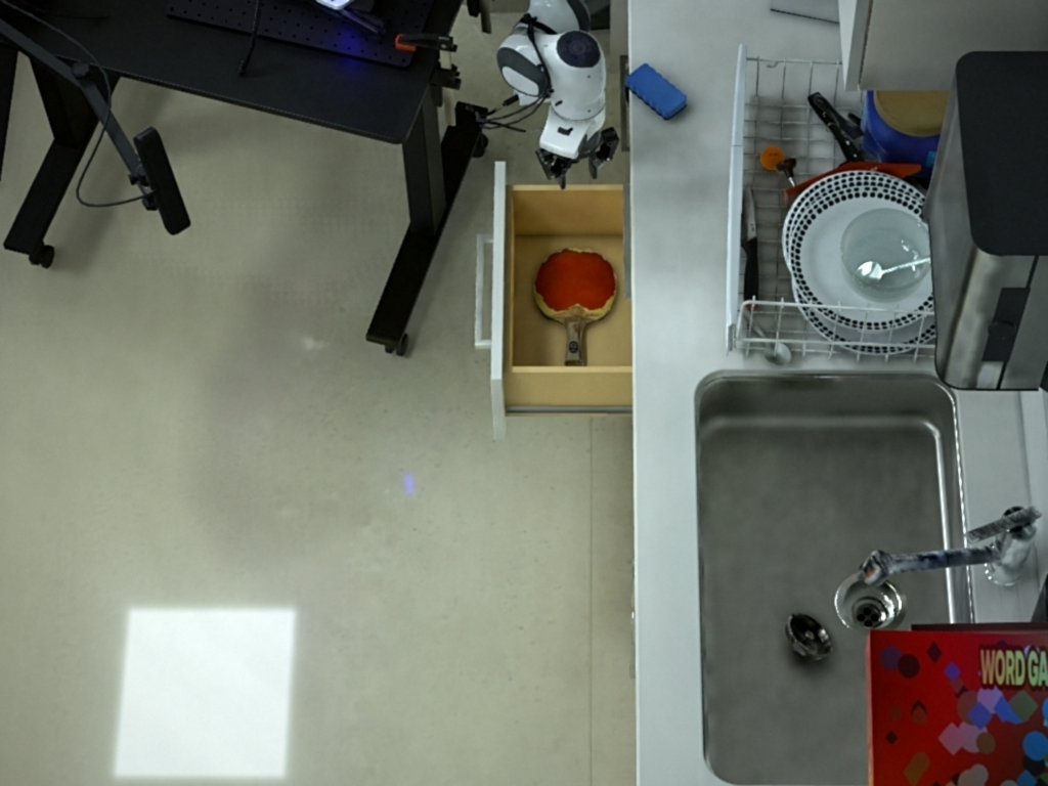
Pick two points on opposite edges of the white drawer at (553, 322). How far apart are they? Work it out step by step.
Physical size ≈ 42.6 cm
Endpoints: (552, 185), (554, 416)
Size in the image = √((554 - 552)² + (416 - 185)²) = 231 px
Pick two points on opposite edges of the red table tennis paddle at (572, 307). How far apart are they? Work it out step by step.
Physical size ≈ 13.4 cm
Endpoints: (538, 307), (611, 307)
Size in the image = 611 - 538 = 73 px
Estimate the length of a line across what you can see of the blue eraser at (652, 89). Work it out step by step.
Physical size ≈ 11.0 cm
Endpoints: (632, 72), (679, 111)
Size in the image = √((679 - 632)² + (111 - 72)²) = 61 px
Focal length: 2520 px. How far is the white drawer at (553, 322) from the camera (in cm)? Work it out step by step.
Distance from the camera = focal length × physical size / size in the image = 2520 × 42.6 / 231 = 464.7 cm
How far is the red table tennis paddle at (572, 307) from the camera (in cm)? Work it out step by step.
Distance from the camera = focal length × physical size / size in the image = 2520 × 13.4 / 73 = 462.6 cm
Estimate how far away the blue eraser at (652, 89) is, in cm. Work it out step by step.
Distance from the camera = focal length × physical size / size in the image = 2520 × 11.0 / 61 = 454.4 cm
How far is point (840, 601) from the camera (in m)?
4.044
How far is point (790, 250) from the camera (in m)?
4.089
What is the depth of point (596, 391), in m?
4.432
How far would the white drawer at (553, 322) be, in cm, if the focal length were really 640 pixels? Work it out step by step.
Distance from the camera = focal length × physical size / size in the image = 640 × 42.6 / 231 = 118.0 cm
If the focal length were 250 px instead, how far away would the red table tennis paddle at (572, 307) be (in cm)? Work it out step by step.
Distance from the camera = focal length × physical size / size in the image = 250 × 13.4 / 73 = 45.9 cm
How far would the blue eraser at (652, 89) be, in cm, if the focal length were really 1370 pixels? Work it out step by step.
Distance from the camera = focal length × physical size / size in the image = 1370 × 11.0 / 61 = 247.0 cm
